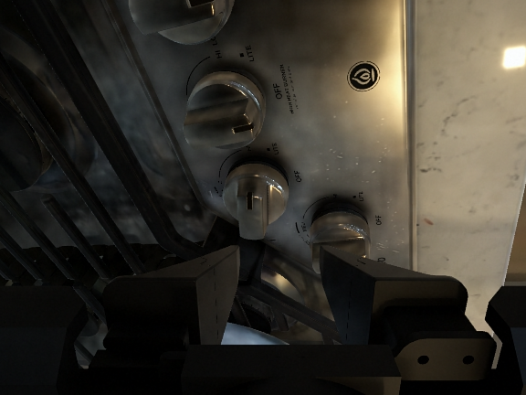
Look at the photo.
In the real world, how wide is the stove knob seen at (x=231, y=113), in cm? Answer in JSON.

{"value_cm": 4}

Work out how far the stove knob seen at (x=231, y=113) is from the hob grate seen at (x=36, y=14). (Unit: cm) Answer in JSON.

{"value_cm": 10}

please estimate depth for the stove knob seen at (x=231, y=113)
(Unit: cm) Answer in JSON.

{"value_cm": 20}

